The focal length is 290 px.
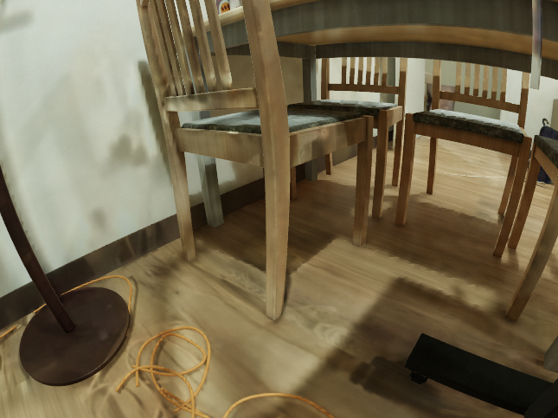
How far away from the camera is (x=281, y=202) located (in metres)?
0.571

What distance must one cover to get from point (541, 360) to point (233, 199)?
1253mm

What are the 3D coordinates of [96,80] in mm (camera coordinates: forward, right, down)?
(686, -556, -389)

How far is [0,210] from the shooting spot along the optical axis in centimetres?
42.0

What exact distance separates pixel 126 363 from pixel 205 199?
2.295 ft

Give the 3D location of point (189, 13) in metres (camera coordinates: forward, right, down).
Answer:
(0.835, -0.327, -0.709)

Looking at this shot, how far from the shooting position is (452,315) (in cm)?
62.3

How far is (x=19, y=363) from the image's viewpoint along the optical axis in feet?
1.540

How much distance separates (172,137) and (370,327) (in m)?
0.748

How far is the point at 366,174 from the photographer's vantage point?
0.844 m

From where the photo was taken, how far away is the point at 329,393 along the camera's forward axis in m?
0.481

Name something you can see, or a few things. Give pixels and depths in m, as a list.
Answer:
- wooden chair (310,136): 0.594 m

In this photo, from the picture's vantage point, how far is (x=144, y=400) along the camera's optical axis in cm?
45.9

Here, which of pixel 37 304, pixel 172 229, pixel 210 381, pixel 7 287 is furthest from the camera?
pixel 172 229

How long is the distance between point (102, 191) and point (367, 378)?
908 millimetres

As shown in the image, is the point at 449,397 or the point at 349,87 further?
the point at 349,87

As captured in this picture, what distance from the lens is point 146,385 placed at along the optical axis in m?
0.494

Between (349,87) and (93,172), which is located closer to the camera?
(93,172)
